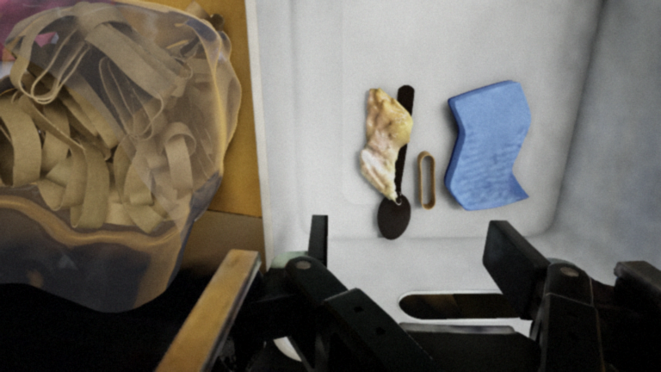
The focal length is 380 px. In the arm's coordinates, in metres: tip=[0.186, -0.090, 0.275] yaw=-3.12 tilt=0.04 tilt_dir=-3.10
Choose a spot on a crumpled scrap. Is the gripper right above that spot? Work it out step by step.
Crumpled scrap: pixel (380, 142)
Where the gripper would land: (360, 134)
Error right in the image ≈ 0.018 m
Error up in the image ≈ -0.005 m
Image right, in the arm's axes = (cos(yaw), sin(yaw)) = (cos(-3.12), sin(-3.12)) = (-1.000, -0.022)
Image up, in the arm's axes = (-sin(yaw), cos(yaw)) = (0.022, -1.000)
Move = error right × image right + error up × image up = 0.018 × (-1.000, -0.022) + (-0.005) × (0.022, -1.000) = (-0.018, 0.005) m
Target = tip + move = (0.186, -0.090) + (-0.018, 0.005) = (0.168, -0.085) m
Distance to move = √((-0.018)² + 0.005²) = 0.019 m
Lined up (within 0.02 m)? 0.019 < 0.02, so yes
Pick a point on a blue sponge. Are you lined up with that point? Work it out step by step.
Blue sponge: pixel (479, 138)
Where the gripper would land: (360, 134)
Error right in the image ≈ 0.105 m
Error up in the image ≈ 0.003 m
Image right, in the arm's axes = (cos(yaw), sin(yaw)) = (cos(-3.12), sin(-3.12)) = (-1.000, -0.022)
Image up, in the arm's axes = (-sin(yaw), cos(yaw)) = (0.022, -1.000)
Move = error right × image right + error up × image up = 0.105 × (-1.000, -0.022) + 0.003 × (0.022, -1.000) = (-0.105, -0.005) m
Target = tip + move = (0.186, -0.090) + (-0.105, -0.005) = (0.081, -0.095) m
Distance to move = √((-0.105)² + (-0.005)²) = 0.105 m
Lined up (within 0.02 m)? 0.105 ≥ 0.02, so no
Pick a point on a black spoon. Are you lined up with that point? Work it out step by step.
Black spoon: pixel (396, 221)
Where the gripper would land: (360, 134)
Error right in the image ≈ 0.038 m
Error up in the image ≈ -0.084 m
Image right, in the arm's axes = (cos(yaw), sin(yaw)) = (cos(-3.12), sin(-3.12)) = (-1.000, -0.022)
Image up, in the arm's axes = (-sin(yaw), cos(yaw)) = (0.022, -1.000)
Move = error right × image right + error up × image up = 0.038 × (-1.000, -0.022) + (-0.084) × (0.022, -1.000) = (-0.040, 0.083) m
Target = tip + move = (0.186, -0.090) + (-0.040, 0.083) = (0.146, -0.007) m
Distance to move = √((-0.040)² + 0.083²) = 0.092 m
Lined up (within 0.02 m)? 0.092 ≥ 0.02, so no
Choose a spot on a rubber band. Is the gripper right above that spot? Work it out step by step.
Rubber band: pixel (424, 153)
Where the gripper would land: (360, 134)
Error right in the image ≈ 0.061 m
Error up in the image ≈ -0.015 m
Image right, in the arm's axes = (cos(yaw), sin(yaw)) = (cos(-3.12), sin(-3.12)) = (-1.000, -0.022)
Image up, in the arm's axes = (-sin(yaw), cos(yaw)) = (0.022, -1.000)
Move = error right × image right + error up × image up = 0.061 × (-1.000, -0.022) + (-0.015) × (0.022, -1.000) = (-0.061, 0.014) m
Target = tip + move = (0.186, -0.090) + (-0.061, 0.014) = (0.125, -0.076) m
Distance to move = √((-0.061)² + 0.014²) = 0.063 m
Lined up (within 0.02 m)? 0.063 ≥ 0.02, so no
